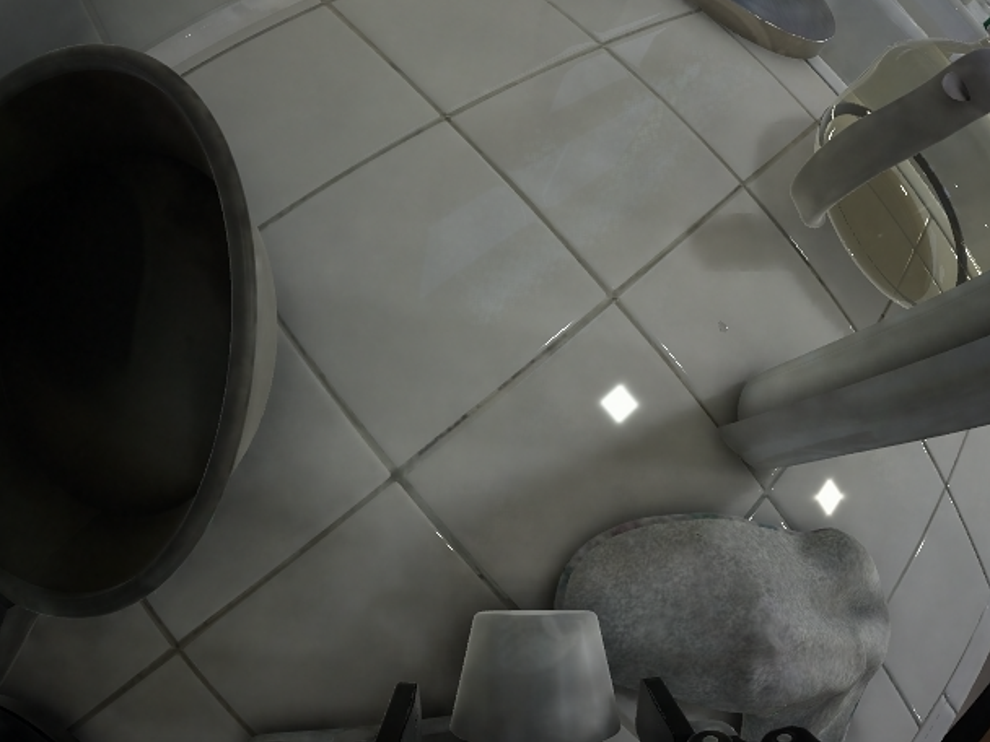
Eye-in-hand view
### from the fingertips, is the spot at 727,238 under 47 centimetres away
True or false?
True.

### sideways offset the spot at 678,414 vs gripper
Right by 6.4 centimetres.

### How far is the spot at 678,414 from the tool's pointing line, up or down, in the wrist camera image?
Up by 9.5 centimetres.

